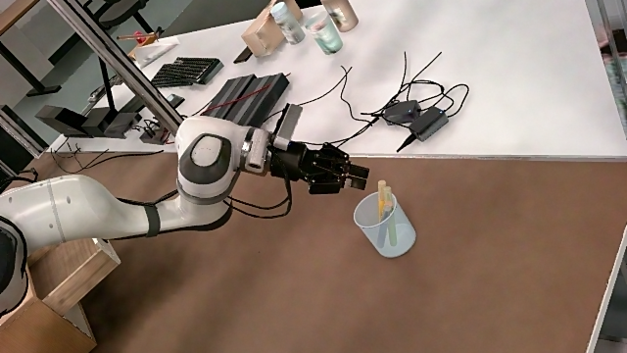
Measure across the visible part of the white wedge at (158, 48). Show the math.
Physical size ≈ 20.5 cm
Edges: (137, 59), (178, 39)
Apparent size = √((178 − 137)² + (59 − 39)²) = 46 px
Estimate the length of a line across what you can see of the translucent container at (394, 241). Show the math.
Physical size ≈ 12.9 cm
Edges: (365, 197), (407, 250)
Apparent size = √((407 − 365)² + (250 − 197)²) = 68 px
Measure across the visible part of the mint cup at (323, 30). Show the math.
Physical size ≈ 13.2 cm
Edges: (313, 15), (337, 51)
Apparent size = √((337 − 313)² + (51 − 15)²) = 43 px
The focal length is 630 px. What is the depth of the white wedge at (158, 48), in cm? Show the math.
Depth = focal length × physical size ÷ apparent size = 630 × 20.5 ÷ 46 = 280.8 cm
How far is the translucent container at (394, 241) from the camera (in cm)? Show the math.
Depth = focal length × physical size ÷ apparent size = 630 × 12.9 ÷ 68 = 119.5 cm
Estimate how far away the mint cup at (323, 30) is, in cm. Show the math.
Depth = focal length × physical size ÷ apparent size = 630 × 13.2 ÷ 43 = 193.4 cm
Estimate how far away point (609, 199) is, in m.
1.05
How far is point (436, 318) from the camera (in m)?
1.06
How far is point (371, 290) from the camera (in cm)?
117.8
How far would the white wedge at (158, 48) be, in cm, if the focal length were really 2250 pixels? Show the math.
Depth = focal length × physical size ÷ apparent size = 2250 × 20.5 ÷ 46 = 1002.7 cm
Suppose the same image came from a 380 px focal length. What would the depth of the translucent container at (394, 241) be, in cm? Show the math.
Depth = focal length × physical size ÷ apparent size = 380 × 12.9 ÷ 68 = 72.1 cm
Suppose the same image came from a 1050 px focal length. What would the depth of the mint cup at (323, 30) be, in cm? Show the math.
Depth = focal length × physical size ÷ apparent size = 1050 × 13.2 ÷ 43 = 322.3 cm
